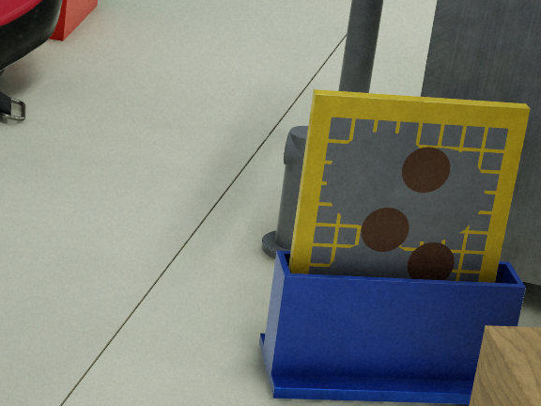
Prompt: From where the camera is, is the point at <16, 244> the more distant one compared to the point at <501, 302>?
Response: yes

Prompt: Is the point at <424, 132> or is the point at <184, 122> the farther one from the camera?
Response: the point at <184, 122>

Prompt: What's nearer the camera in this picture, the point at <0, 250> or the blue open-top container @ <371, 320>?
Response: the blue open-top container @ <371, 320>

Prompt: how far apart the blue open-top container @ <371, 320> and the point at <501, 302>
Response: 2.4 inches

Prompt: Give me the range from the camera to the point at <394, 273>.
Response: 26.1 inches

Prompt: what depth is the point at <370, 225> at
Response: 25.7 inches

